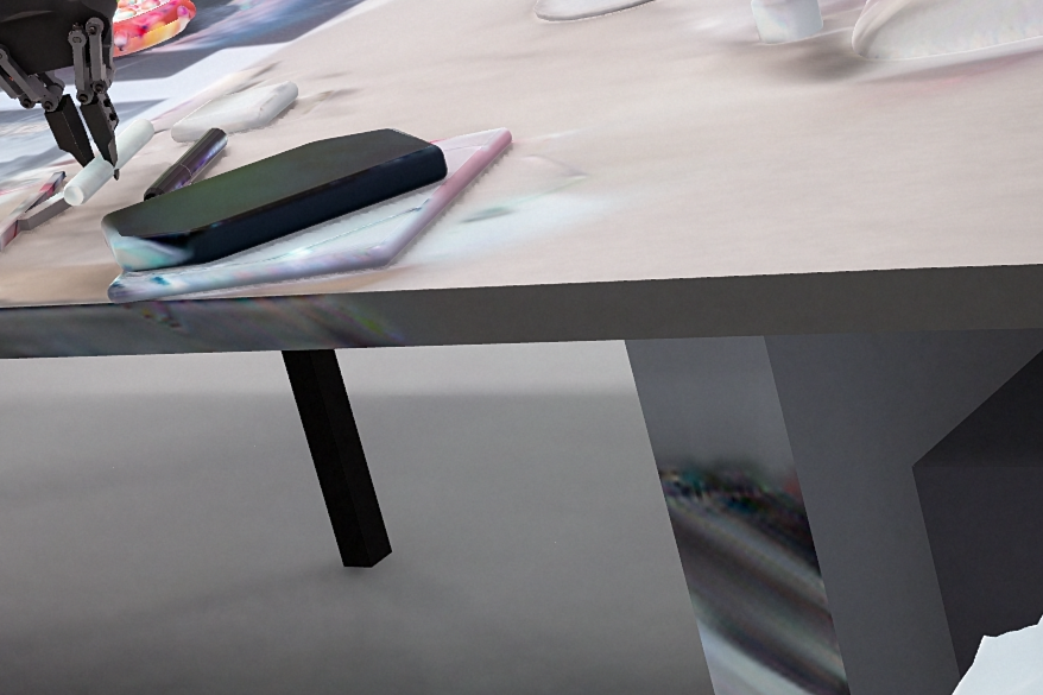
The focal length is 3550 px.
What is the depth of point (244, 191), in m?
2.015
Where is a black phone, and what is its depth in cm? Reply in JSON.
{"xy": [361, 165], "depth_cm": 200.2}
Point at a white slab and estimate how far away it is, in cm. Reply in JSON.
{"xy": [232, 113], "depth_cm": 229.1}
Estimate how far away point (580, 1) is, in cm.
237.4
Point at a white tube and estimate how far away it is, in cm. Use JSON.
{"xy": [132, 143], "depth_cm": 222.5}
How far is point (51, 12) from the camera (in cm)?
211.5
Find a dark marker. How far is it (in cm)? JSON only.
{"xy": [212, 145], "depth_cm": 223.2}
